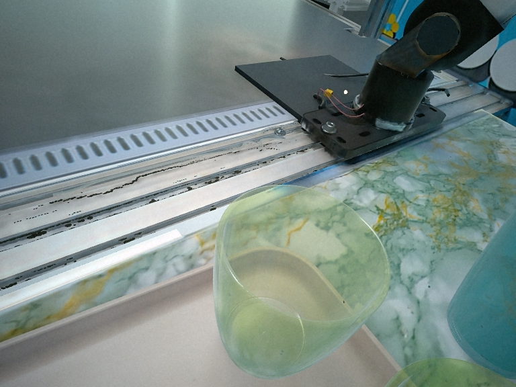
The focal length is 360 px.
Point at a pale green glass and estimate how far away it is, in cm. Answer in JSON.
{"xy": [273, 250], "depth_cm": 19.9}
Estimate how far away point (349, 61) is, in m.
0.565
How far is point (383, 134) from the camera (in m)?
0.379
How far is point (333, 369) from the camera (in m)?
0.193
